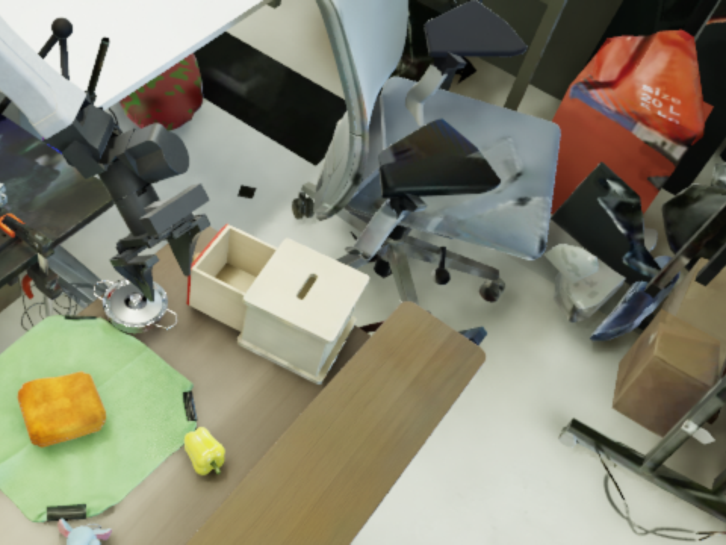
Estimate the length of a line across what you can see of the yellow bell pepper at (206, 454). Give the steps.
Actual span: about 5.9 cm
Edge pixels: (195, 430), (213, 469)
Span in pixels = sqrt((213 - 195)^2 + (469 - 430)^2) = 43 px
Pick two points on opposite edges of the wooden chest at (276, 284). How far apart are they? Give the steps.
Actual span: about 18.2 cm
Edge pixels: (245, 347), (297, 243)
Span in pixels = sqrt((297 - 245)^2 + (347 - 243)^2) = 116 px
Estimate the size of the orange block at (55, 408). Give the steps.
Actual span: about 10.3 cm
Edge pixels: (24, 418), (99, 395)
Span in pixels = sqrt((99 - 24)^2 + (418 - 395)^2) = 78 px
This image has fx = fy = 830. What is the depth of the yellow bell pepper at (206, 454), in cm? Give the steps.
Distance from the camera = focal length * actual span / span in pixels = 830 * 5.9 / 43 = 113.9 cm
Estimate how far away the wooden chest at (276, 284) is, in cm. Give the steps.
Distance from the camera = focal length * actual span / span in pixels = 830 * 18.2 / 116 = 130.2 cm
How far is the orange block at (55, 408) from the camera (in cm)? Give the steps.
Distance from the camera = focal length * actual span / span in pixels = 830 * 10.3 / 78 = 109.6 cm
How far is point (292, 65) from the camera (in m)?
2.928
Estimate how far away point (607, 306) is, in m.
2.437
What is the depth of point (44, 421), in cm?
110.9
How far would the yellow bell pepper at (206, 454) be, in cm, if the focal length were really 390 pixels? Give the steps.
Distance from the camera = focal length * actual span / span in pixels = 390 * 5.9 / 43 = 53.5 cm
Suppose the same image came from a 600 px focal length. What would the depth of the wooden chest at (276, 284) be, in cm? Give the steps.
Distance from the camera = focal length * actual span / span in pixels = 600 * 18.2 / 116 = 94.1 cm
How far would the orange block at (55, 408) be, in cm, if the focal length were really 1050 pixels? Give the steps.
Distance from the camera = focal length * actual span / span in pixels = 1050 * 10.3 / 78 = 138.7 cm
